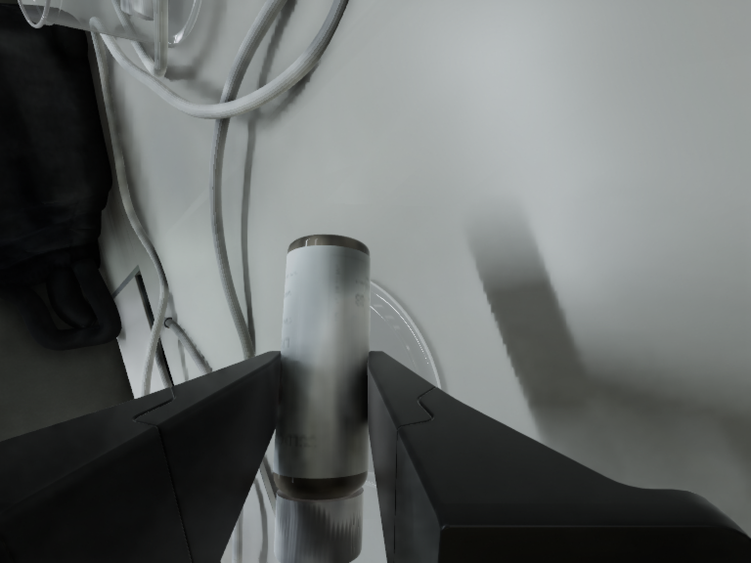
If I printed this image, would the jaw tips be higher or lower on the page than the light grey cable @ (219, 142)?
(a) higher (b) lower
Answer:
(b) lower
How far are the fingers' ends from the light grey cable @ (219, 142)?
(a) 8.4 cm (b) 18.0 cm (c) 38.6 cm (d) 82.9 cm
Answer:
(b) 18.0 cm
